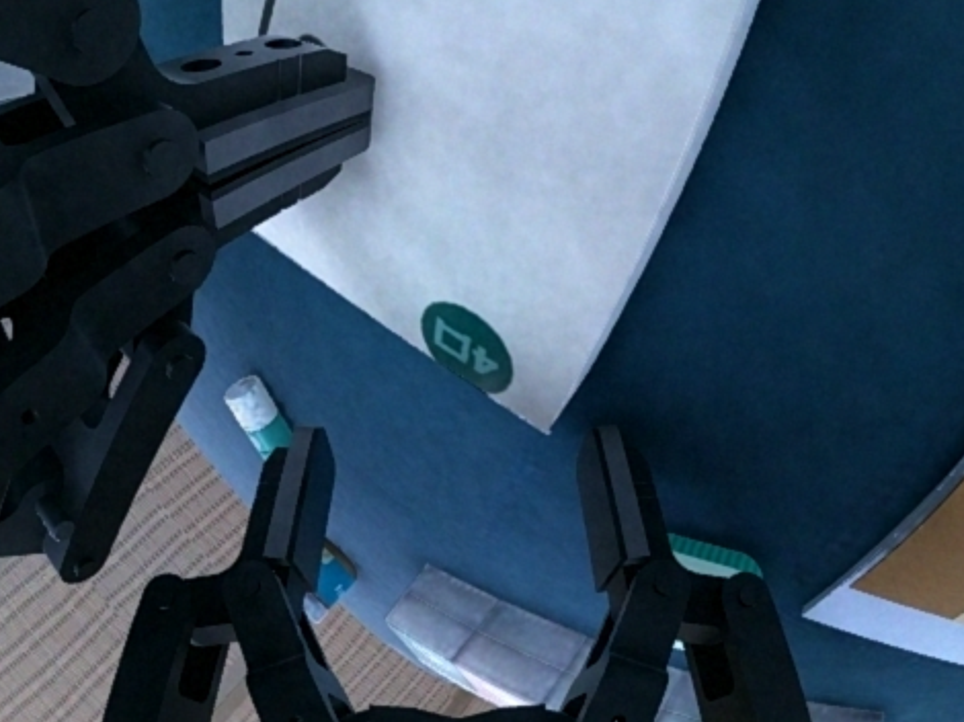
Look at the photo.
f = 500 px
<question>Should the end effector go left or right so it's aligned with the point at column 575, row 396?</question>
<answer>Right</answer>
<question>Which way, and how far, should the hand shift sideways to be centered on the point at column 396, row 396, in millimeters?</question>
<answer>Left 22 mm</answer>
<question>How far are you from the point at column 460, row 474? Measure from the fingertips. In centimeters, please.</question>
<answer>Around 7.2 cm</answer>
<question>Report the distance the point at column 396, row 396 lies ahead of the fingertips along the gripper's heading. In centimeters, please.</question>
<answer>Around 4.9 cm</answer>
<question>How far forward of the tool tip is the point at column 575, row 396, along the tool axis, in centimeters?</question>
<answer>Around 1.1 cm</answer>
